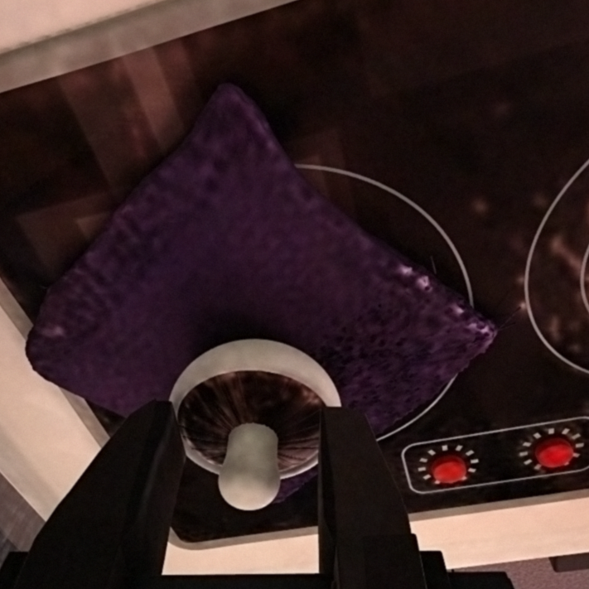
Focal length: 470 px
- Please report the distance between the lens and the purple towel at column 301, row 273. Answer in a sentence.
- The distance from the camera to the purple towel at column 301, row 273 is 123 mm.
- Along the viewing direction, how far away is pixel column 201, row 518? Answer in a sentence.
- The distance between the lens and pixel column 201, row 518 is 196 mm.
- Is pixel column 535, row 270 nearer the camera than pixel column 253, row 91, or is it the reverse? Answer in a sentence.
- Looking at pixel column 535, row 270 and pixel column 253, row 91, what sits nearer the lens is pixel column 253, row 91.
